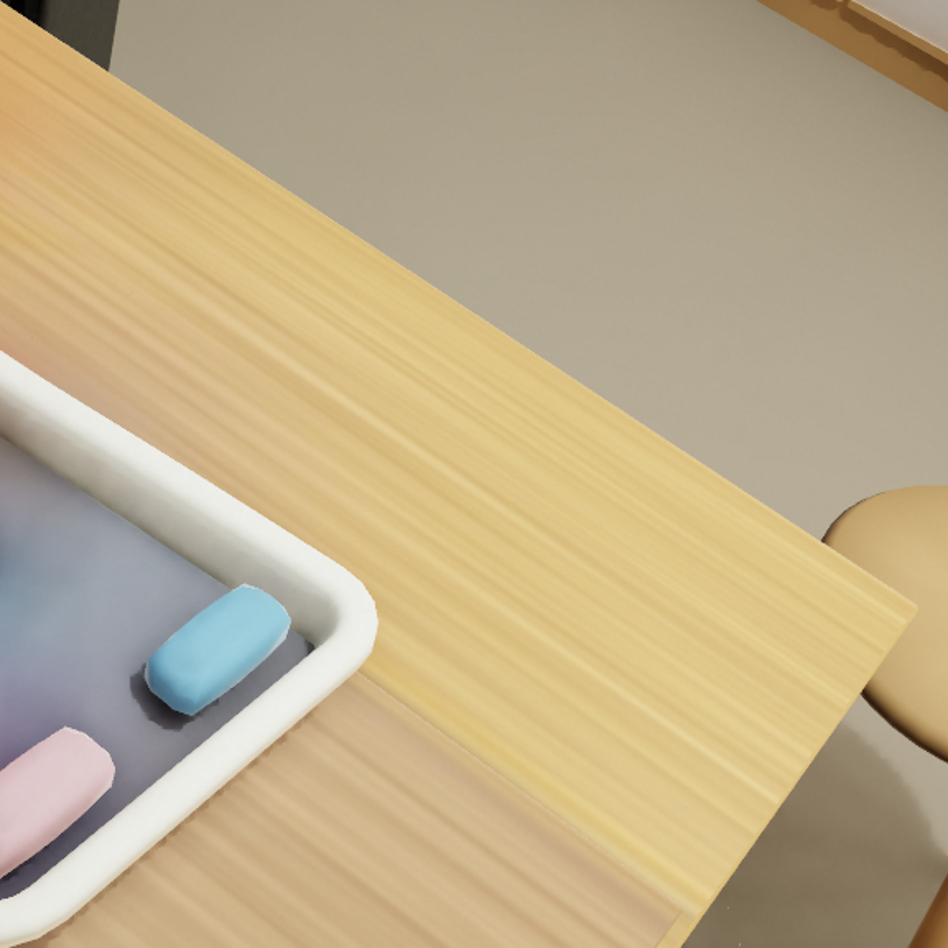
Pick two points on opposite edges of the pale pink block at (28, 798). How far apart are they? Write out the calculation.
Real span: about 3.5 cm
Edges: (3, 768), (59, 836)
Span in the image = sqrt((59 - 3)^2 + (836 - 768)^2) = 88 px
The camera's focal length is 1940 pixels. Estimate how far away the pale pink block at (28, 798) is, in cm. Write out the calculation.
Distance from the camera = focal length * real span / span in the image = 1940 * 3.5 / 88 = 77.2 cm
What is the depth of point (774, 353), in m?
2.484
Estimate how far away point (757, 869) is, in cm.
191.7
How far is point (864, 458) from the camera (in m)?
2.388
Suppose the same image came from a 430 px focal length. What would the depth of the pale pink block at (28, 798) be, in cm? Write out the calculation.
Distance from the camera = focal length * real span / span in the image = 430 * 3.5 / 88 = 17.1 cm
